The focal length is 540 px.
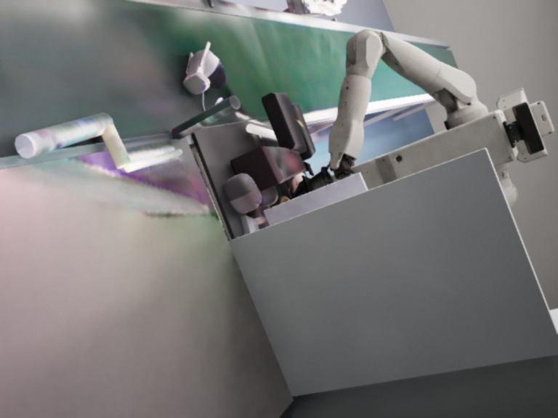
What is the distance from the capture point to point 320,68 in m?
2.65

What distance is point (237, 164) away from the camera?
1686mm

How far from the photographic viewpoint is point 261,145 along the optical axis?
1.91 m

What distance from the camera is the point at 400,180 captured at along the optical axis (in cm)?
132.1

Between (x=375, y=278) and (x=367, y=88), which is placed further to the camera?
(x=367, y=88)

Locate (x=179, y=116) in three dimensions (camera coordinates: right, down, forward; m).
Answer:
(-0.295, -0.276, 1.605)

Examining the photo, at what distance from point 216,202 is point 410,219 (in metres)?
0.60

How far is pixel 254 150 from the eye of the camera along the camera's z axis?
1.64 metres

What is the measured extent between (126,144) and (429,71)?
1.14 m

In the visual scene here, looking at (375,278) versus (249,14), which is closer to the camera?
(375,278)

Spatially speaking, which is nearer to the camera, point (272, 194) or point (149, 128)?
point (149, 128)

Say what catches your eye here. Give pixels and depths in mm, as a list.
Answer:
- black box (280, 109): 1731 mm

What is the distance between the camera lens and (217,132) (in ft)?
5.61

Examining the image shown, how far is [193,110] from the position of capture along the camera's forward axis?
167.2 centimetres

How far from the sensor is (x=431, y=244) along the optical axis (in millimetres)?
1321

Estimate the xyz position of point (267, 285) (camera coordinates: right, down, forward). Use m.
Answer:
(-0.035, 0.224, 1.573)

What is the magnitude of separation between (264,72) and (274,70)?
0.09 meters

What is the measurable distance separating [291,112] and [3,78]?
2.944 feet
